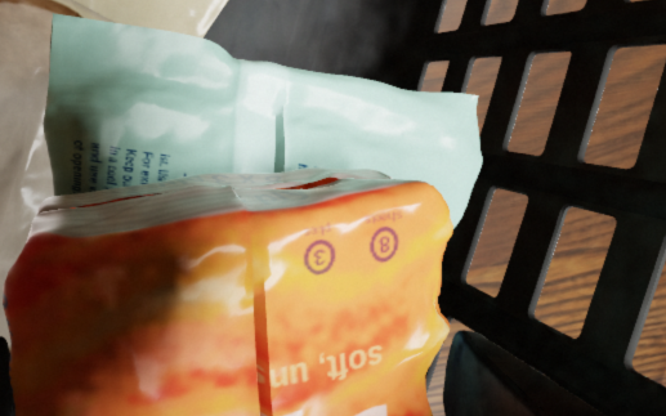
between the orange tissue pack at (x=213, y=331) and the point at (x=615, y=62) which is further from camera point at (x=615, y=62)
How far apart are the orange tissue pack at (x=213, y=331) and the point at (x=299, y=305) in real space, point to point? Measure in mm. 11
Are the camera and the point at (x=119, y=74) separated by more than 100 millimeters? no
